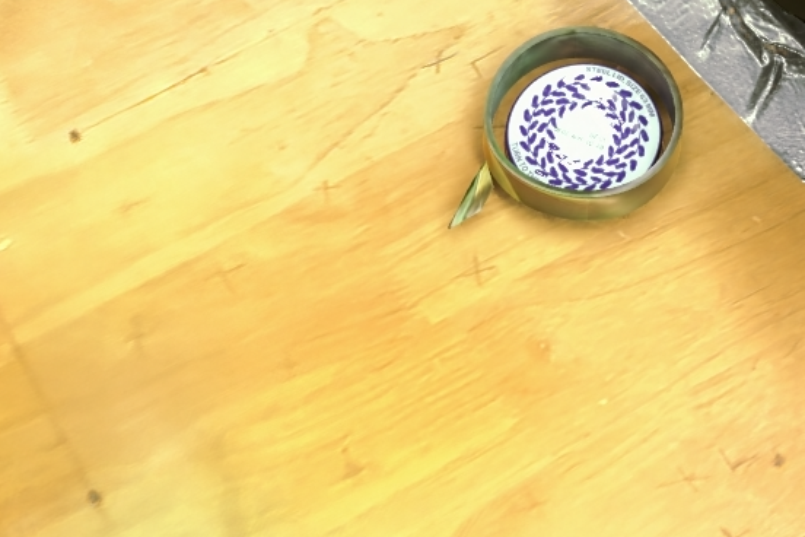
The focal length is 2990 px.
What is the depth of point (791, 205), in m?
1.229
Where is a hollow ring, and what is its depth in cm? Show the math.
Pixel: (527, 53)
Edge pixels: (482, 129), (683, 117)
Size in the image = sqrt((683 - 482)**2 + (129 - 117)**2) = 201 px
Actual size ~ 8.2 cm
Distance = focal length * actual size / size in the image = 2990 * 8.2 / 201 = 122.0 cm
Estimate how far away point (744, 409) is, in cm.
119.8
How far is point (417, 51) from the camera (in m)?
1.270
